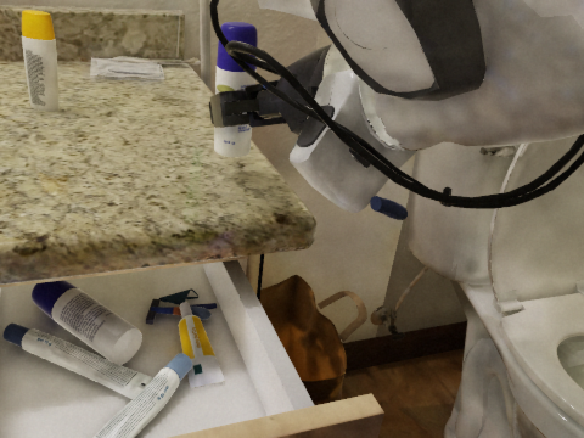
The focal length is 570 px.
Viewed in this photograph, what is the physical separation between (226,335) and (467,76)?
359 mm

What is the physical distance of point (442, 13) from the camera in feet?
0.82

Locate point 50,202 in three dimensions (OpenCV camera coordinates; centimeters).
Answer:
(-21.2, -1.4, 48.5)

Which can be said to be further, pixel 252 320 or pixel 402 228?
pixel 402 228

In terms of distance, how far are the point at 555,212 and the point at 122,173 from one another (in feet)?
2.86

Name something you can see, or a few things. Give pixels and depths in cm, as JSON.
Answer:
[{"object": "small white bottle", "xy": [38, 91], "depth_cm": 66.4}, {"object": "toilet", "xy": [533, 340], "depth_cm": 105.4}, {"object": "white container", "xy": [117, 332], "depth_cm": 48.1}, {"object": "flat packet", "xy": [142, 69], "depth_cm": 86.2}]

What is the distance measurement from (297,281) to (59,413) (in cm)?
77.9

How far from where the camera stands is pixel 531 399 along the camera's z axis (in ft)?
3.22

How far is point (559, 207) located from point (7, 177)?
3.194 ft

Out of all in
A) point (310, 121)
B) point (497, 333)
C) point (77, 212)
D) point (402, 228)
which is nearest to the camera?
point (310, 121)

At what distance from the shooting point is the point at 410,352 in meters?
1.59

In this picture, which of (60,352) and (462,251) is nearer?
(60,352)

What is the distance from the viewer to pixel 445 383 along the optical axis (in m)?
1.53

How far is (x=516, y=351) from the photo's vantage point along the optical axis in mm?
1026

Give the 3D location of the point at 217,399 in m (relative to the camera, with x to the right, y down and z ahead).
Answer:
(-0.063, 0.153, 0.476)

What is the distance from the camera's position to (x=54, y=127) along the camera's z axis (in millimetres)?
637

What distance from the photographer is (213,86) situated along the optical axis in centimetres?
101.4

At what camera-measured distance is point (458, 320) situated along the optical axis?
161.3cm
